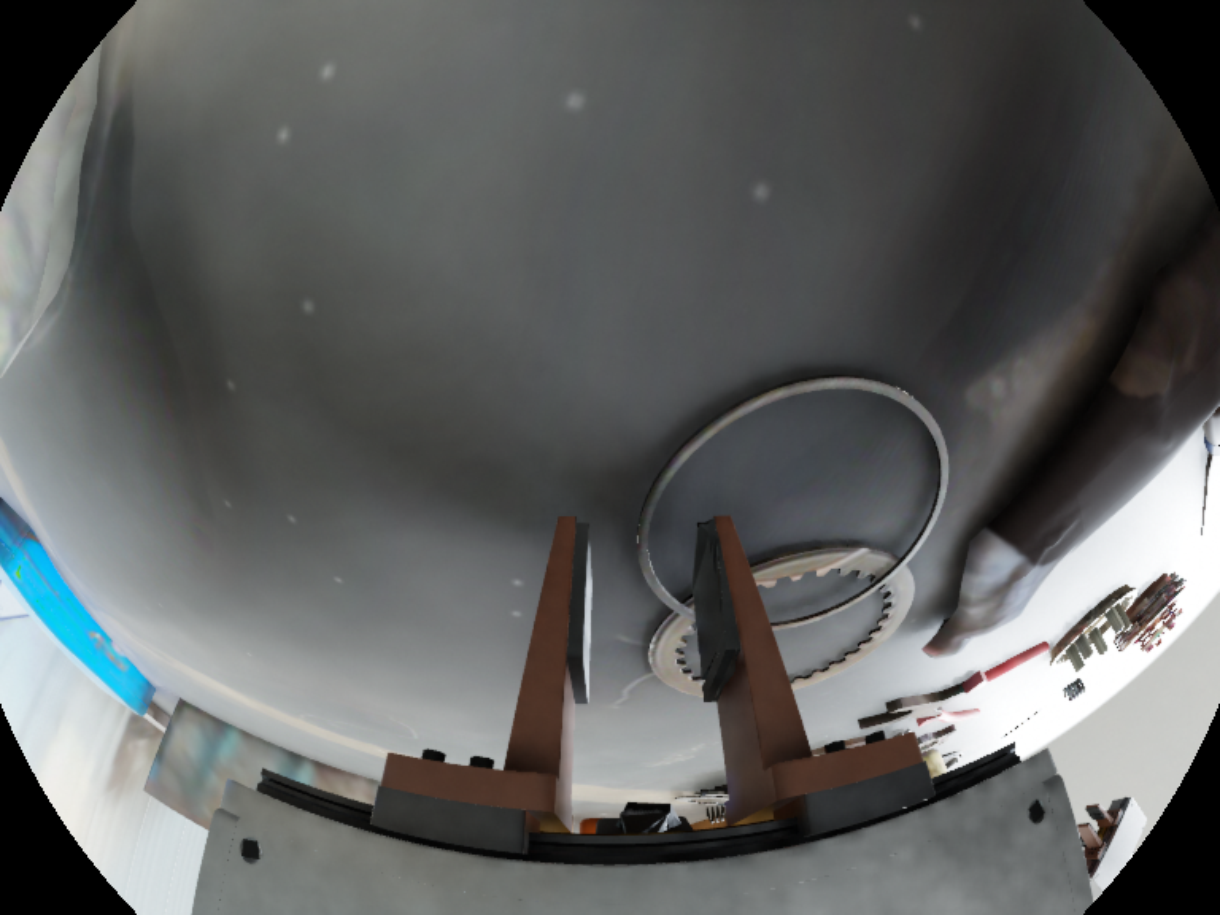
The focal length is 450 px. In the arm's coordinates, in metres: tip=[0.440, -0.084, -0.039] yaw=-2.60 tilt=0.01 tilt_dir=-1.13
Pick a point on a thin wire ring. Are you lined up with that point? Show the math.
Thin wire ring: at (642, 534)
Where the gripper would land: (641, 533)
Gap right in the image ≈ 0.000 m
Gap up in the image ≈ -0.001 m
Image right, in the arm's axes = (cos(yaw), sin(yaw)) = (cos(-2.60), sin(-2.60)) = (-0.857, -0.516)
Image up, in the arm's axes = (-sin(yaw), cos(yaw)) = (0.516, -0.857)
Move = gap right × image right + gap up × image up = 0.000 × (-0.857, -0.516) + (-0.001) × (0.516, -0.857) = (-0.001, 0.001) m
New position = tip + move = (0.440, -0.084) + (-0.001, 0.001) = (0.439, -0.083) m
Length of the move = √((-0.001)² + 0.001²) = 0.001 m
Lined up (within 0.02 m)? 0.001 < 0.02, so yes
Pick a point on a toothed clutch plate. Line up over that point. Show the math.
Toothed clutch plate: at (822, 558)
Where the gripper would land: (641, 533)
Gap right in the image ≈ 0.058 m
Gap up in the image ≈ -0.015 m
Image right, in the arm's axes = (cos(yaw), sin(yaw)) = (cos(-2.60), sin(-2.60)) = (-0.857, -0.516)
Image up, in the arm's axes = (-sin(yaw), cos(yaw)) = (0.516, -0.857)
Move = gap right × image right + gap up × image up = 0.058 × (-0.857, -0.516) + (-0.015) × (0.516, -0.857) = (-0.057, -0.017) m
New position = tip + move = (0.440, -0.084) + (-0.057, -0.017) = (0.383, -0.101) m
Length of the move = √((-0.057)² + (-0.017)²) = 0.059 m
Lined up already (within 0.02 m)? 0.059 ≥ 0.02, so no
